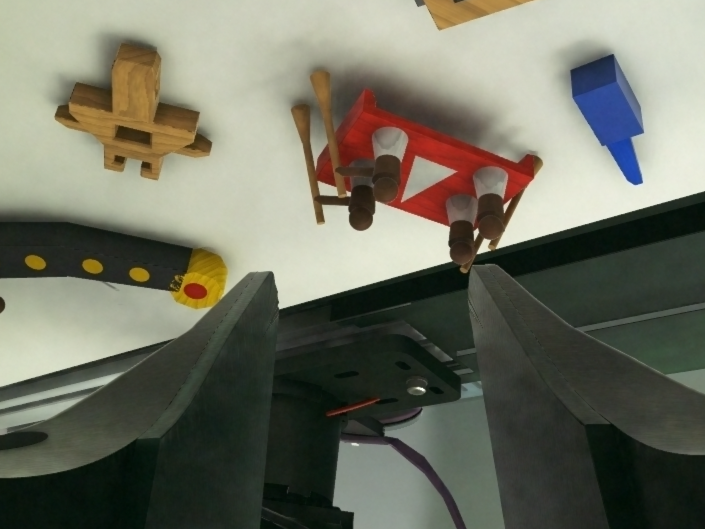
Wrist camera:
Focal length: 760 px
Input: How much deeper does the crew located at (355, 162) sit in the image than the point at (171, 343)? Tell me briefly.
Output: Close to 15.4 cm.
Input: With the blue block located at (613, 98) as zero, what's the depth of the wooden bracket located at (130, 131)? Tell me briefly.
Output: Around 4.6 cm deeper.
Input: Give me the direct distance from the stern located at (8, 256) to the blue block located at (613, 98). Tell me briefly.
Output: ~26.3 cm
